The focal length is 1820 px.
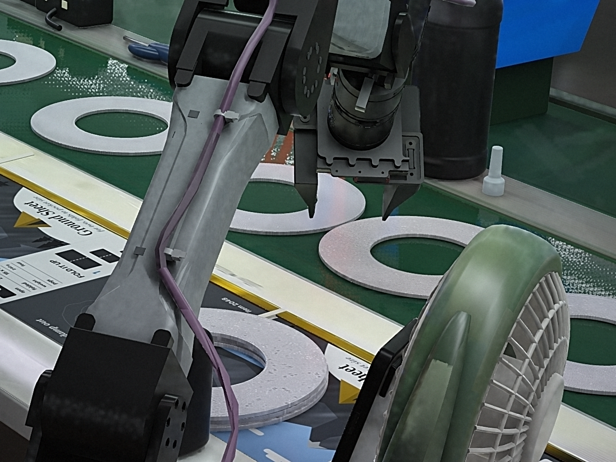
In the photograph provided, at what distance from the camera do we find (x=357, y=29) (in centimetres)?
136.2

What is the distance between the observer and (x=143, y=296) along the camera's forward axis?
1.107 meters

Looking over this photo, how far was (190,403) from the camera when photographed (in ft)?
4.240

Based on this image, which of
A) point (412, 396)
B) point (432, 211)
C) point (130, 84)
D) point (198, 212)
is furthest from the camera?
point (130, 84)

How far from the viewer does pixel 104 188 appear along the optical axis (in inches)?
71.62

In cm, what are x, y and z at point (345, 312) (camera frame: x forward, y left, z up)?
(156.8, -3.3, -7.0)

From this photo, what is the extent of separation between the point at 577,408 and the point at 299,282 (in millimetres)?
306

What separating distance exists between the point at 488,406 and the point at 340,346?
1.446ft

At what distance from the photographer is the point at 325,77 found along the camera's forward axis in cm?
148.2

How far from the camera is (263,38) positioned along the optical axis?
118.6cm

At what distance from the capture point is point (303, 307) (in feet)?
5.158

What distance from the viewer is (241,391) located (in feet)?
4.553

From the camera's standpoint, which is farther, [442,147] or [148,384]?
[442,147]

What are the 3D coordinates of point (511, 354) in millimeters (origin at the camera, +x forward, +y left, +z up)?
(1242, -139, -85)

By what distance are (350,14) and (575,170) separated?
0.692 metres

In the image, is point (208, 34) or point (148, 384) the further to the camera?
point (208, 34)

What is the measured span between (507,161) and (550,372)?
0.876m

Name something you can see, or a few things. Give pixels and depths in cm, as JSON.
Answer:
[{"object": "white ring", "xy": [346, 248], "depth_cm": 170.8}, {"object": "green fan", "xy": [514, 289], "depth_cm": 108.2}, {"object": "small white nozzle cap", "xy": [489, 186], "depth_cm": 187.2}]
